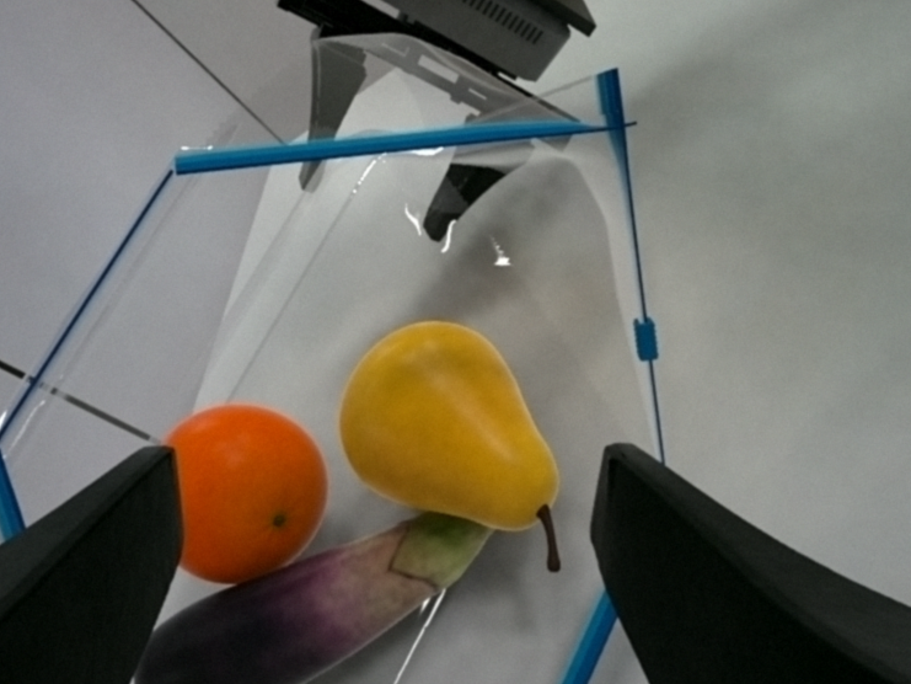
Straight-line range from the fingertips to the yellow pear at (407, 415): 9.5 centimetres.
From the current fingertip position, the dark purple eggplant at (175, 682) is reached by moving 8.4 centimetres to the left, 14.1 centimetres down and 7.9 centimetres forward.
